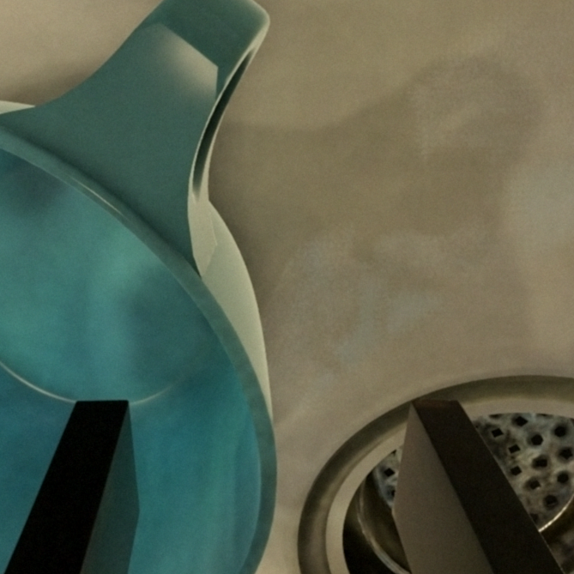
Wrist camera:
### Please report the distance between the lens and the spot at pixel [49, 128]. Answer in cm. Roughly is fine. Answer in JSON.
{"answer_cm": 6}

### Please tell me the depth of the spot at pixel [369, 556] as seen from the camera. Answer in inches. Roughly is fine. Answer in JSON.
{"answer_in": 8}

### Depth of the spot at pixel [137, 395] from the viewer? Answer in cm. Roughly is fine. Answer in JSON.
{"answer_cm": 14}

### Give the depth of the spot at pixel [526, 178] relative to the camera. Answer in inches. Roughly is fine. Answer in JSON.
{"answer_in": 5}

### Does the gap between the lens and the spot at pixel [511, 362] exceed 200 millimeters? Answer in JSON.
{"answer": false}

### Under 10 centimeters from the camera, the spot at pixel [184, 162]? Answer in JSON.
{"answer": true}

